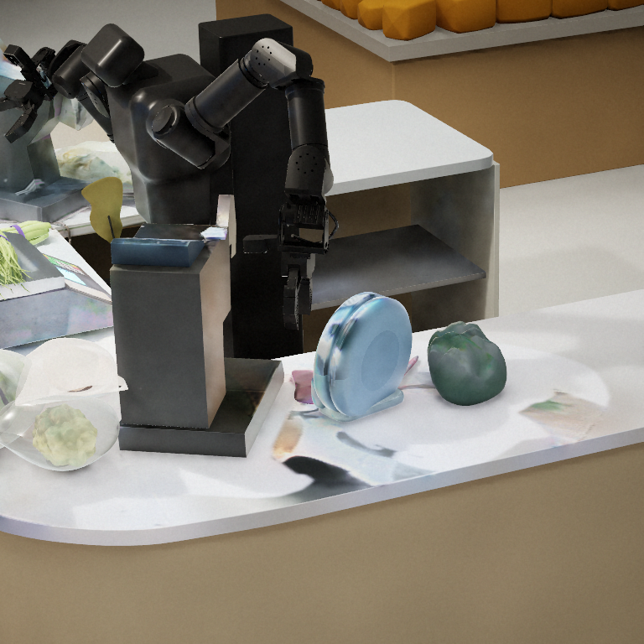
> Please estimate how far the spot at pixel <619, 314> lies from the blue desk fan near <352, 343>. A rough figure will do. Spell it out.
eighty-three centimetres
> Who is nearer to the camera, the spot at pixel <62, 166> or the dark boxy machine near <170, 278>?
the dark boxy machine near <170, 278>
> Which is more close to camera, the spot at pixel <619, 314> or the spot at pixel <39, 526>?
the spot at pixel <39, 526>
> Tell me how far into the scene the blue desk fan near <352, 343> sits, measured from the camera. A rough figure will do. Spell it out.
four hundred two centimetres
> Length of the straight line joining the spot at pixel <420, 521> and the dark boxy machine near <170, 278>? A rough figure will do. Spell it out.
sixty-seven centimetres
> Would you say the spot at pixel <418, 407> is behind the spot at pixel <397, 219>, depth-wise, from the camera's view? True or false?
false
